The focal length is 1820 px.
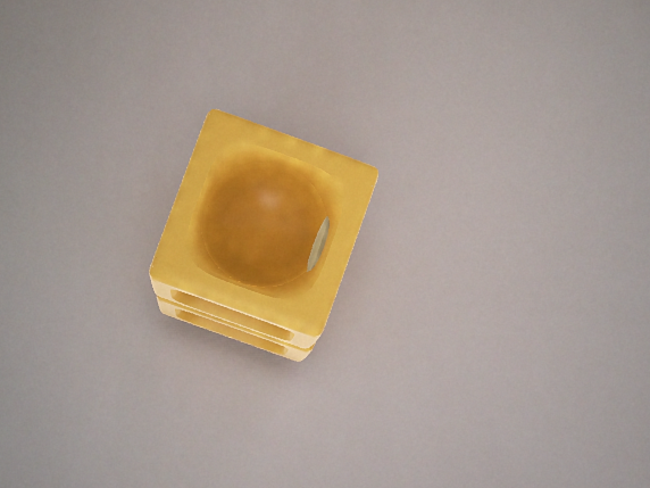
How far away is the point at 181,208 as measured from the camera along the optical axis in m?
0.436

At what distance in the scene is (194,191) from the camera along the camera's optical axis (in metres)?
0.436

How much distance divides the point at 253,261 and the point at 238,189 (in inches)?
0.71

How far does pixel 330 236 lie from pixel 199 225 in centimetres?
3.2

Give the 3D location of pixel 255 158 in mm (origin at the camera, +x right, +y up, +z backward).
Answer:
(-17, 21, -443)

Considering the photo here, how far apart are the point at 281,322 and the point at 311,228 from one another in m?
0.027

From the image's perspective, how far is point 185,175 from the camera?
43.8 centimetres

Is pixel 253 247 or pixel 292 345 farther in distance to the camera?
pixel 292 345

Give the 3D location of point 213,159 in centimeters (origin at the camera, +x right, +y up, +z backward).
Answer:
(-2.7, 2.0, -43.8)

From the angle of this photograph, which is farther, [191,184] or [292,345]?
[292,345]

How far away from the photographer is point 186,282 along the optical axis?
43.4 centimetres

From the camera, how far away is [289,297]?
1.427ft

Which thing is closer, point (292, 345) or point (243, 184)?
point (243, 184)

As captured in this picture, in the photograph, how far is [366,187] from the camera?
1.442 ft

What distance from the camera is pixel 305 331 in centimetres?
43.5

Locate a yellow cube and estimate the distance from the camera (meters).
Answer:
(233, 233), 0.448 meters

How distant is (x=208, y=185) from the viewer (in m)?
0.439
